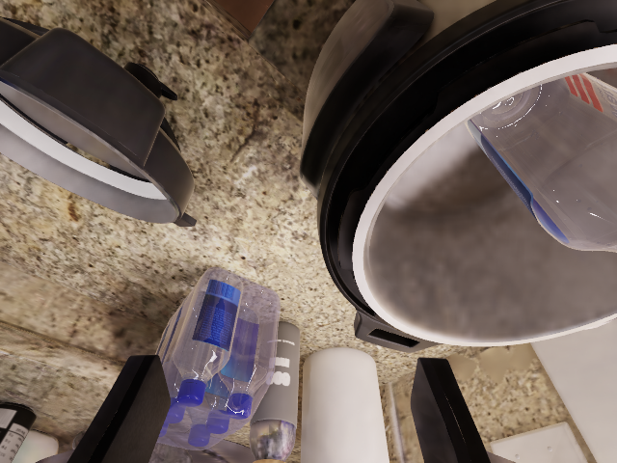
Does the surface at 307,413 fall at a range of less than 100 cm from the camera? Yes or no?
yes
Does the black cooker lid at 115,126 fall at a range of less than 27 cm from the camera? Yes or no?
yes
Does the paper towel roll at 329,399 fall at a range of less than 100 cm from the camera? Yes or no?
yes
